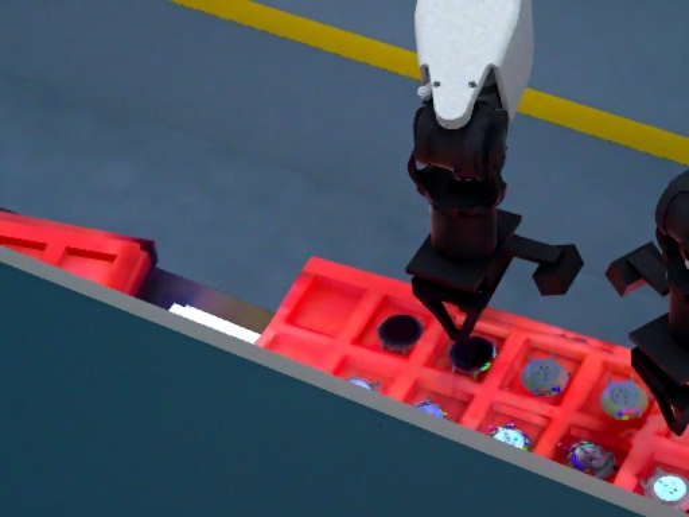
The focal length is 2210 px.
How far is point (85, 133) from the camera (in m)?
3.656
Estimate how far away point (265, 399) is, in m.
1.434
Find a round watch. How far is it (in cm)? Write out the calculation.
Position in the image: (544, 372)
Edges: (526, 367), (567, 383)
Apparent size = √((567 − 526)² + (383 − 367)²) = 44 px
Real size ≈ 4.1 cm
Distance = focal length × real size / apparent size = 2210 × 4.1 / 44 = 205.9 cm
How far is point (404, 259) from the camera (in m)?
3.378
